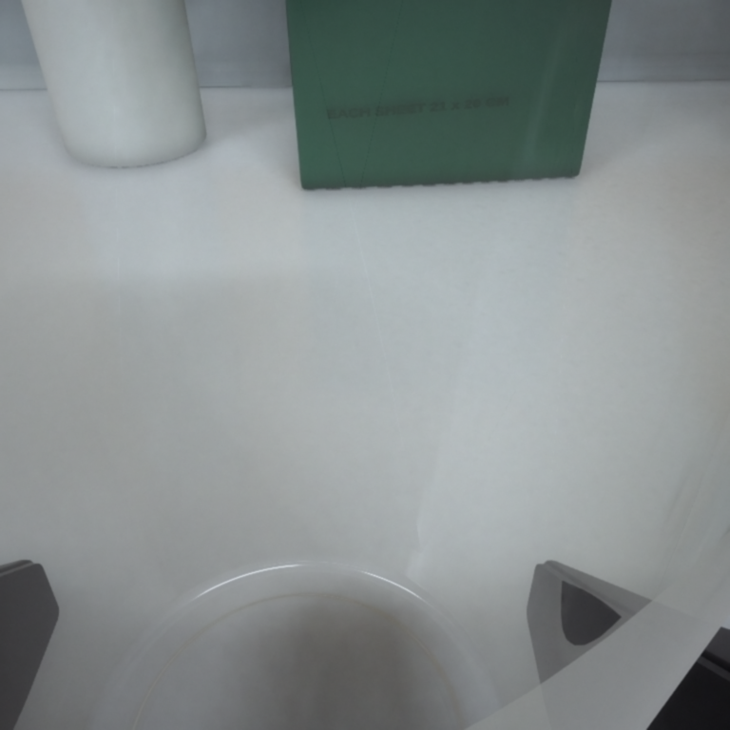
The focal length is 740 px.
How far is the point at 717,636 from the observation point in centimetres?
6.0

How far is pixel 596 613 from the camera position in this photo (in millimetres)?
76

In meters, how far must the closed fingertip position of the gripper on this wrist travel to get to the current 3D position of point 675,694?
0.058

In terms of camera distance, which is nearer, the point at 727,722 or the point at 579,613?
the point at 727,722

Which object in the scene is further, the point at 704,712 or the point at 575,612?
the point at 575,612

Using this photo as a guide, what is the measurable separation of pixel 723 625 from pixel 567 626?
8.1 centimetres

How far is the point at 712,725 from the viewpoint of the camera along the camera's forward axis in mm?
53

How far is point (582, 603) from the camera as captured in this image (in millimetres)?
80

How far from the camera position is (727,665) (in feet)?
0.174

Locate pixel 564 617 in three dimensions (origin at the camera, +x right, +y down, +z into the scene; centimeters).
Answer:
(2.4, 3.0, 8.7)

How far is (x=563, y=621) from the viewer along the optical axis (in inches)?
3.45

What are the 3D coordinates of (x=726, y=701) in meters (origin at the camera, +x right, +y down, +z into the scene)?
(0.025, 0.023, 0.051)

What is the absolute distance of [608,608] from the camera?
0.073 m

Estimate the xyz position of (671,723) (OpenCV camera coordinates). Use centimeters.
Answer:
(2.5, 2.9, 6.0)

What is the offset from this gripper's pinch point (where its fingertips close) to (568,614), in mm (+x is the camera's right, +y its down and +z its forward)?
(34, -2, -19)

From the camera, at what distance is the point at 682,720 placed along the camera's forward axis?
58 millimetres

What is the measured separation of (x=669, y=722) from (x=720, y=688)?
0.034 feet

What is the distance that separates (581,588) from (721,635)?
2.3 cm

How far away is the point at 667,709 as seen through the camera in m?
0.060

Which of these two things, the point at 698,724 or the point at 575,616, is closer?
the point at 698,724
